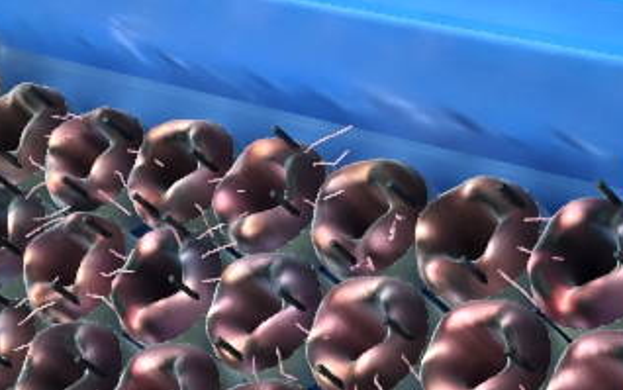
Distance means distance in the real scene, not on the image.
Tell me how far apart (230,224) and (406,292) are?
67 millimetres

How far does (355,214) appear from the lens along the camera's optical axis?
0.575 metres

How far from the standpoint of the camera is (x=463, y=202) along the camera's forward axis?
21.54 inches

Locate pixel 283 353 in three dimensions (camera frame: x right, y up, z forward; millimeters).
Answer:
(-8, -42, 560)

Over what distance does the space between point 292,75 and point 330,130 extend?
2.3 cm

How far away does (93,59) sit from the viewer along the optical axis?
684mm

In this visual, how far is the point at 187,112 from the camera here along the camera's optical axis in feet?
2.147

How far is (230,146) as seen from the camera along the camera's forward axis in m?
0.609

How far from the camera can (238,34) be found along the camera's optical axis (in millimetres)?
596

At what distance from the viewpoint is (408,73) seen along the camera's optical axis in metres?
0.557

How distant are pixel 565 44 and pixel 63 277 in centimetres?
19.8

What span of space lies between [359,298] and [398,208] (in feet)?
0.086

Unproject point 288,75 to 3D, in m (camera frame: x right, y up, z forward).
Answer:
(-0.006, 0.034, 0.605)

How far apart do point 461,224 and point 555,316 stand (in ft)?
0.143

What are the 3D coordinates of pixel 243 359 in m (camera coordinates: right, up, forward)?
(-0.018, -0.044, 0.564)

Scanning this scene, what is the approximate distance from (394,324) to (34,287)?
0.132m

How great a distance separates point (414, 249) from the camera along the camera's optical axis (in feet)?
1.828

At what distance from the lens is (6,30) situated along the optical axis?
0.705 m
